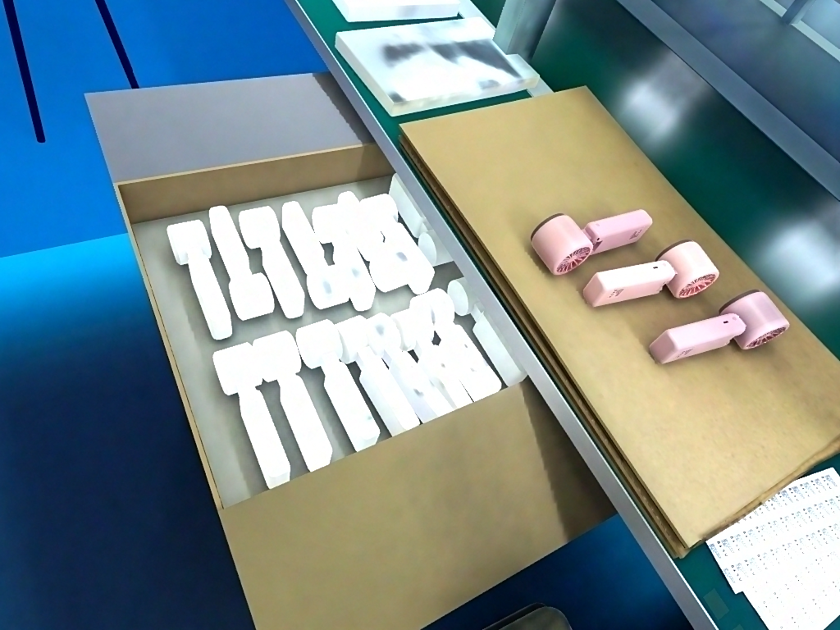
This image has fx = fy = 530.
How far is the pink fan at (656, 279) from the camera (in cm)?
69.0
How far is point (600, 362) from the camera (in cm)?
61.9
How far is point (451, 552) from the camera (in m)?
0.607
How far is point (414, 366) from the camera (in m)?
0.689
